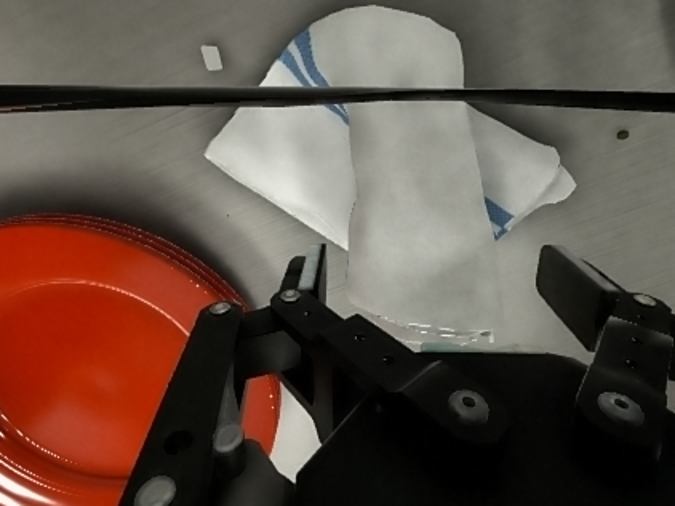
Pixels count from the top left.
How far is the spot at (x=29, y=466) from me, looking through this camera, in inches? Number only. 12.6
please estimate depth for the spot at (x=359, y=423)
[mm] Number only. 79
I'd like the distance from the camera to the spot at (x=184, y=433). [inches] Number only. 3.0
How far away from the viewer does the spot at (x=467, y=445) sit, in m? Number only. 0.066
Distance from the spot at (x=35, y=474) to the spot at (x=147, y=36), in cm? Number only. 32.7
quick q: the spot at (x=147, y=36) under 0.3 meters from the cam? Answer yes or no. yes
